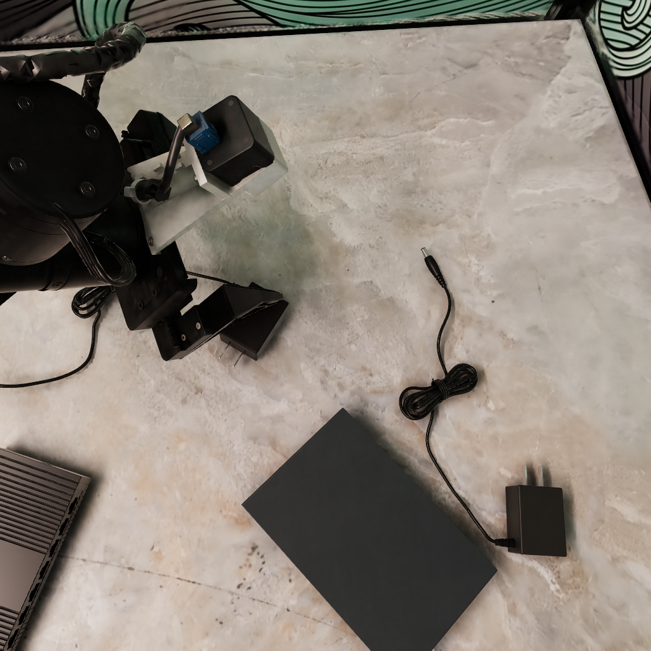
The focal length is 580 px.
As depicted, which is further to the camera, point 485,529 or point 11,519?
point 485,529

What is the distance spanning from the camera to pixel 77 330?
1.483 ft

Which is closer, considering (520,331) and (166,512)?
(166,512)

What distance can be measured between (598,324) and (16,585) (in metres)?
0.488

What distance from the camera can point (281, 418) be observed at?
0.450 meters

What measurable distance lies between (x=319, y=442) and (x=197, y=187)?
7.95 inches

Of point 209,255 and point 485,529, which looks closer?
point 485,529

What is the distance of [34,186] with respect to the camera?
21.7 cm

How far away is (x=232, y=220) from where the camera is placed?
496mm

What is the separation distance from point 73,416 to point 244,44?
14.82 inches

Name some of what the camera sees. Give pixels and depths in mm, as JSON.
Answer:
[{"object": "dark grey box", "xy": [395, 545], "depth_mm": 404}, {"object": "black power adapter", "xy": [536, 523], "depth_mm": 422}]

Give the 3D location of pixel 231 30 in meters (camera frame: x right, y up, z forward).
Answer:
(-0.100, 0.316, 0.619)

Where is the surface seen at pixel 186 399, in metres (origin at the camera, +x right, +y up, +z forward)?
(-0.107, -0.057, 0.445)

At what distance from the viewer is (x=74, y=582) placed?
39.9 centimetres

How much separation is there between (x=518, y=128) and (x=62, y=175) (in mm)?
464

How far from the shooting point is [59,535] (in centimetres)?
39.4

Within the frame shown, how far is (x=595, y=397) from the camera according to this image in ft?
1.592

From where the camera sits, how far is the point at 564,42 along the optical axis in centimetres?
60.3
